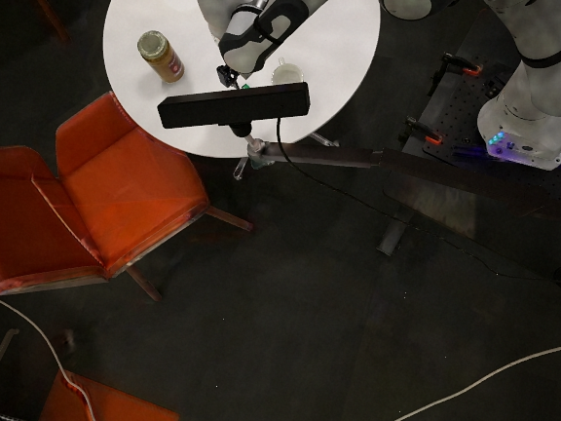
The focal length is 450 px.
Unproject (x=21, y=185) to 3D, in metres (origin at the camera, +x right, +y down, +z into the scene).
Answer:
(-0.903, -0.087, 1.608)

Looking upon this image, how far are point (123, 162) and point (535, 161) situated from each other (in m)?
1.373

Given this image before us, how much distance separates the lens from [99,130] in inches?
66.73

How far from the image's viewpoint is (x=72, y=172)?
177.1cm

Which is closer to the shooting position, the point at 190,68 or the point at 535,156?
the point at 535,156

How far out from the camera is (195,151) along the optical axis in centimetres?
137.8

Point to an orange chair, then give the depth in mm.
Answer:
(20, 231), 1466 mm

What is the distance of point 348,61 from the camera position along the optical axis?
4.479 feet

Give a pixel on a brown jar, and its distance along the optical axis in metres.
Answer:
(168, 71), 1.371 metres

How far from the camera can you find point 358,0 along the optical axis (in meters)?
1.404

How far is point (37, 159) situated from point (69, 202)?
0.190m

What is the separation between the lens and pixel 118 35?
4.950 feet

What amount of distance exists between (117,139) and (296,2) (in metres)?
1.203

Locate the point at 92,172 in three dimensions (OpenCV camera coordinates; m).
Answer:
(-0.717, -0.147, 1.741)

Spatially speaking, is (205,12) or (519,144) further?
(519,144)

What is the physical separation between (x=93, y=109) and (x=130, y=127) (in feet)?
0.481

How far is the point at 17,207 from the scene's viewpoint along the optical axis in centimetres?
152.0

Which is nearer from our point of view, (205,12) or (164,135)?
(205,12)

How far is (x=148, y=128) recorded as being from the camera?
1419mm
